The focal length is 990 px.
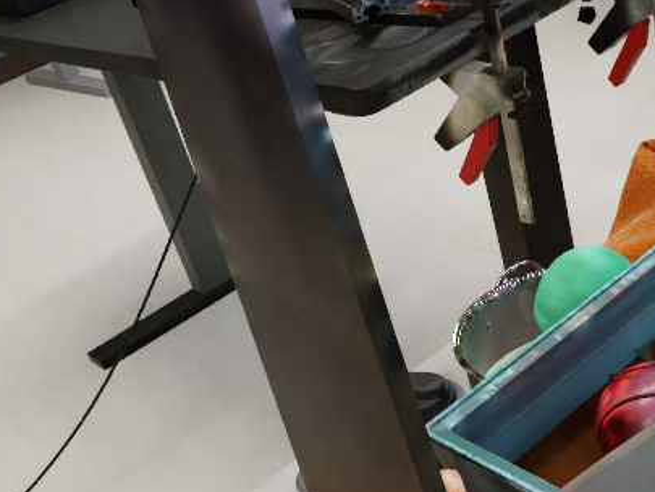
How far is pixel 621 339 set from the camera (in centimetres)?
44.6

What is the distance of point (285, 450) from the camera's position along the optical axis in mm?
1619

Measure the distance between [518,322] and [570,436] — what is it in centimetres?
21.1

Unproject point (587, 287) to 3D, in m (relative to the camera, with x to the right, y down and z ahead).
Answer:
(0.146, 0.023, 0.550)

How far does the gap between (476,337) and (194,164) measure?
1.055 feet

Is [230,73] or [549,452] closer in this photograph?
[230,73]

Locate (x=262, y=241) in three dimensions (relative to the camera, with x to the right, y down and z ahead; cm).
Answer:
(-2.0, -0.1, 31.2)

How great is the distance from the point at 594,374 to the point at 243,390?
1.412 metres

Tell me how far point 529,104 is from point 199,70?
919 mm

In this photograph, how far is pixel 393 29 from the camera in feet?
3.318

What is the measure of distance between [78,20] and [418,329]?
792 millimetres

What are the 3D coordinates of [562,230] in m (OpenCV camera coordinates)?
(0.296, -0.020, 1.244)

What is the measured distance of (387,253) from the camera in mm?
2122

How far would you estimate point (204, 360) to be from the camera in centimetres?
193.8

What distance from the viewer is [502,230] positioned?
1232 mm

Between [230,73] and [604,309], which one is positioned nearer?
[230,73]

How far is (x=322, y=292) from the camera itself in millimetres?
297

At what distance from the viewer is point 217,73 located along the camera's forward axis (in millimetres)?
281

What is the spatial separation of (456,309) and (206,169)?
1.569m

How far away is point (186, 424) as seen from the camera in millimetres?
1761
